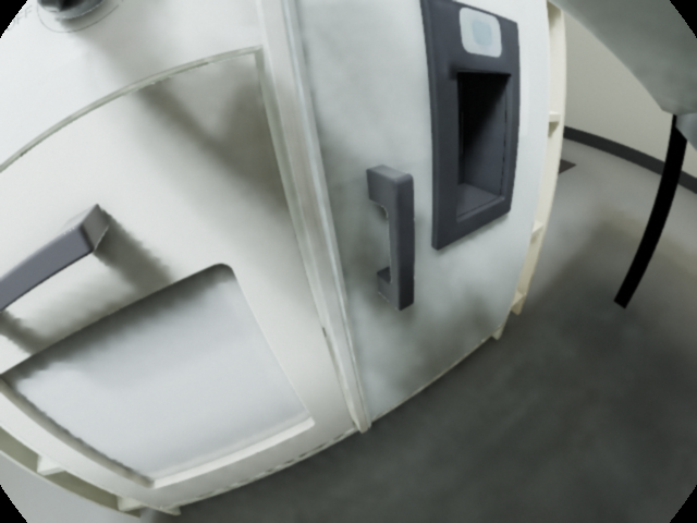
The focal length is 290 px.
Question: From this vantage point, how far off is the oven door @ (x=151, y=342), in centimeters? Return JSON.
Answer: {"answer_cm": 14.3}

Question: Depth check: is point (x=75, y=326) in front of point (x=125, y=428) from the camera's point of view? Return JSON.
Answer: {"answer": true}

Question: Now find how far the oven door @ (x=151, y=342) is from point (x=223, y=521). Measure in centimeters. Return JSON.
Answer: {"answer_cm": 32.2}

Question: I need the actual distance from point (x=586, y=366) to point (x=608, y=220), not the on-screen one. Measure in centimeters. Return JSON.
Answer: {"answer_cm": 66.3}

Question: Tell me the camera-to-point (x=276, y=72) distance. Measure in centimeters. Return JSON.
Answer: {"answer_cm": 10.0}

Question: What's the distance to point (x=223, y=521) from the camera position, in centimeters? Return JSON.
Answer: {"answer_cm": 24.5}

